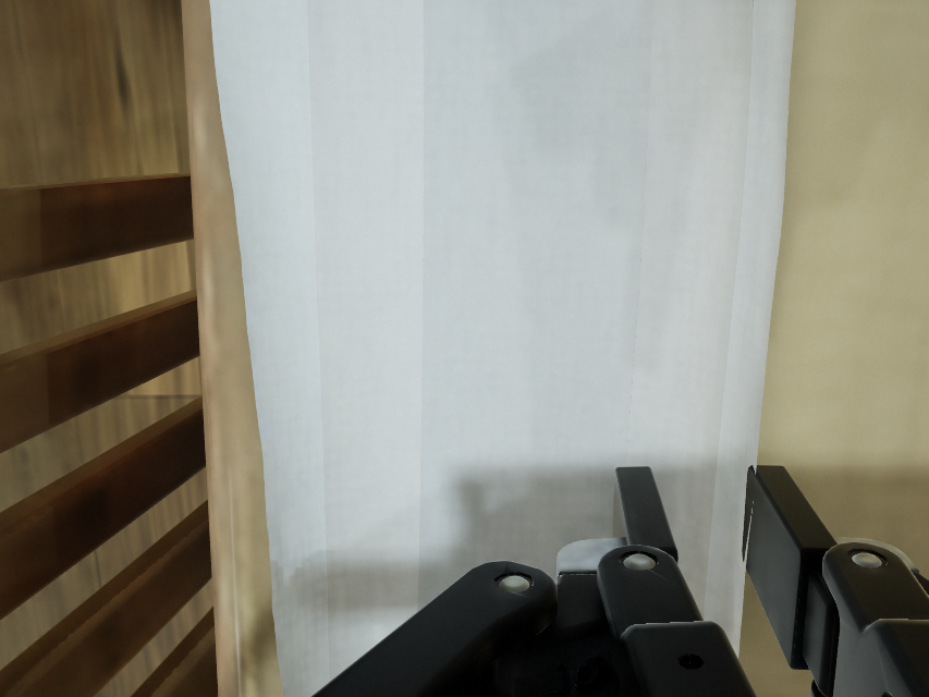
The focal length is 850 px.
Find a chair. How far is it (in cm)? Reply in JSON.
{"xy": [90, 518], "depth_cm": 26.5}
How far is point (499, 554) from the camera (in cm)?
20.9
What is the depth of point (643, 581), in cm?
12.0
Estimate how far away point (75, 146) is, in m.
0.933
